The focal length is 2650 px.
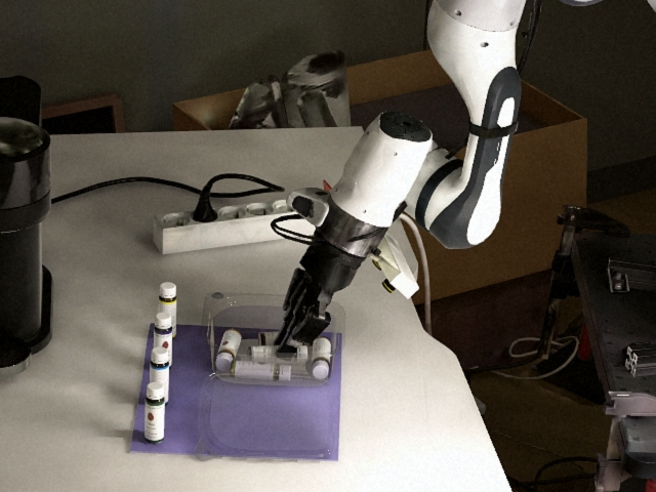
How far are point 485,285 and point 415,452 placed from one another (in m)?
1.546

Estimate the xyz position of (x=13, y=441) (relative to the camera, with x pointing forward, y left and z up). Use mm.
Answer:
(3281, 390, -242)

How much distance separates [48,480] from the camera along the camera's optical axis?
3204mm

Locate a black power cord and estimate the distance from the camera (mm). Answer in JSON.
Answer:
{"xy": [80, 191], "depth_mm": 3899}

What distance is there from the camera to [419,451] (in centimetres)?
330.1

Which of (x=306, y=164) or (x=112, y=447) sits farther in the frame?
(x=306, y=164)

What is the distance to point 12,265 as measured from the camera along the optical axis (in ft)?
11.194

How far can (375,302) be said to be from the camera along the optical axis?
143.52 inches

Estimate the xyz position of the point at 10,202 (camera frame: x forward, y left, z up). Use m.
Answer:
(3.329, 0.399, 0.055)

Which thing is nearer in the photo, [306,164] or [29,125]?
[29,125]

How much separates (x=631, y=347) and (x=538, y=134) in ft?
4.474

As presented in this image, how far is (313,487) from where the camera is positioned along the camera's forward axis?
3216 mm

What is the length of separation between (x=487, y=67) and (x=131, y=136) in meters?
0.963

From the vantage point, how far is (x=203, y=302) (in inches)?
142.65

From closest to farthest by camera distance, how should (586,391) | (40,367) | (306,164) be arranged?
(40,367) < (306,164) < (586,391)

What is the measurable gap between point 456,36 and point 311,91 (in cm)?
140.3

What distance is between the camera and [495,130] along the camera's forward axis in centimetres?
330.1

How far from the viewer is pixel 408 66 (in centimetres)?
505.6
